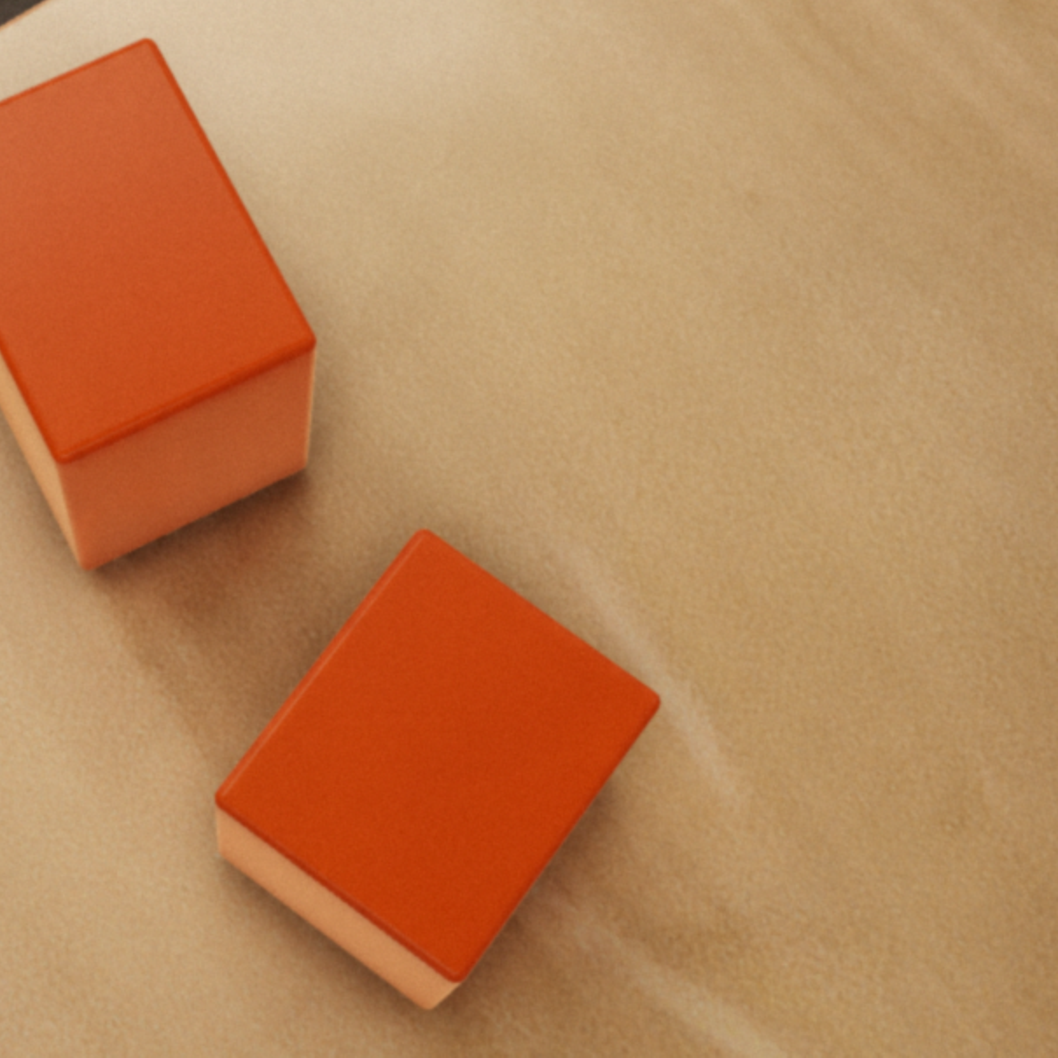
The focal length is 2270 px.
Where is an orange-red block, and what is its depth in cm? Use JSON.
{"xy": [478, 721], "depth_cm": 20.5}
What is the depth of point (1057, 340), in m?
0.252
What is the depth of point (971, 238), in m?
0.255
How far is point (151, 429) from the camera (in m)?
0.210
